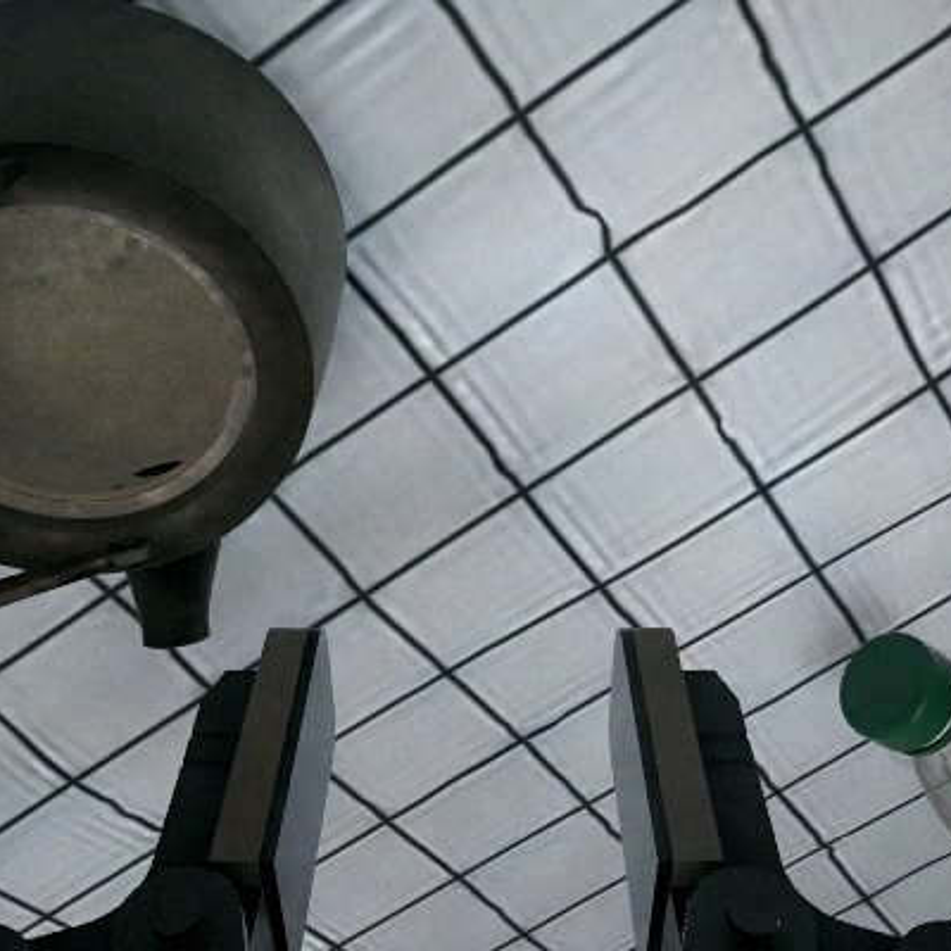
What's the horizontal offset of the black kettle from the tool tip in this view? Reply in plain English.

0.085 m left, more or less.

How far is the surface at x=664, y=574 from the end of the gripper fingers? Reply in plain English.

It's 0.160 m.

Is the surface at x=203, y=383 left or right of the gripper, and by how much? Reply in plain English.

0.059 m left, roughly.

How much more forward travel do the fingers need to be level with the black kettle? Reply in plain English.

The black kettle: 0.107 m.

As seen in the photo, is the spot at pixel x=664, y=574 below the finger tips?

No.

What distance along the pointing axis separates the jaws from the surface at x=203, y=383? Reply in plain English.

0.112 m ahead.

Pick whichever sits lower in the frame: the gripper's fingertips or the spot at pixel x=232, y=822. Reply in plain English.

The spot at pixel x=232, y=822 is lower in the frame.

